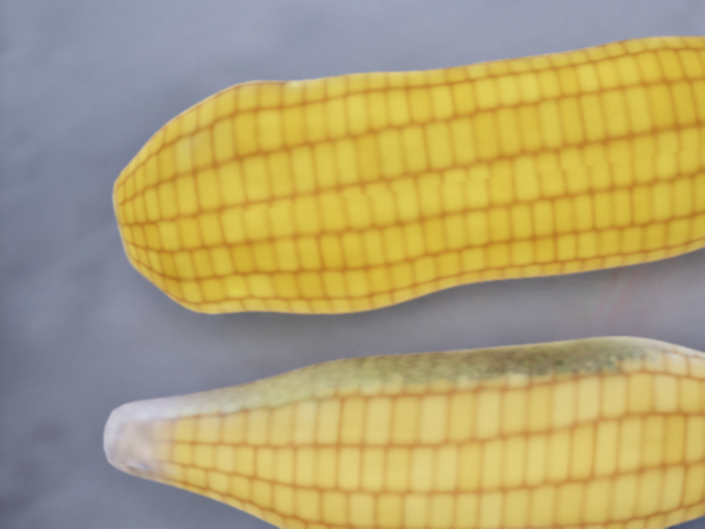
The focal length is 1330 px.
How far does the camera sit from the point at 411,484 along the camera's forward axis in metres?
0.254

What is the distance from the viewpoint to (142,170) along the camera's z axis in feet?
0.962

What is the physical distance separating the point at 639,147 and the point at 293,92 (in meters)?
0.075

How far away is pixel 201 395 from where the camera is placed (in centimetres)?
26.7

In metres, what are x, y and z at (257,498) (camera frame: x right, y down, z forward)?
(-0.019, 0.046, 0.261)

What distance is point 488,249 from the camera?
11.32 inches

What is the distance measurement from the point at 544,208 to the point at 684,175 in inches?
1.18

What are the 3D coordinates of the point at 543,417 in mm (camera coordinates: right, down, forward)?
(36, 29, 252)

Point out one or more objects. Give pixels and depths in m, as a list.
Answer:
- yellow corn ear (489, 185): 0.280 m

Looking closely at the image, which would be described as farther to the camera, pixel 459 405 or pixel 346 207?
pixel 346 207

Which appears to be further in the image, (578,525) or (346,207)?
(346,207)

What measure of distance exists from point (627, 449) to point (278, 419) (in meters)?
0.067

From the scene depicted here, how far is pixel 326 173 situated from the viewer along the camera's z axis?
0.280m

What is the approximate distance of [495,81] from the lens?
0.287 metres

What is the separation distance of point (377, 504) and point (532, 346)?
0.045 metres

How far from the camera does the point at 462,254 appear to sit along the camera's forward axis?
28.8 cm

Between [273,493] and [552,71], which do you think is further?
[552,71]

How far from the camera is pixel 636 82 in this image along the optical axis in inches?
11.05
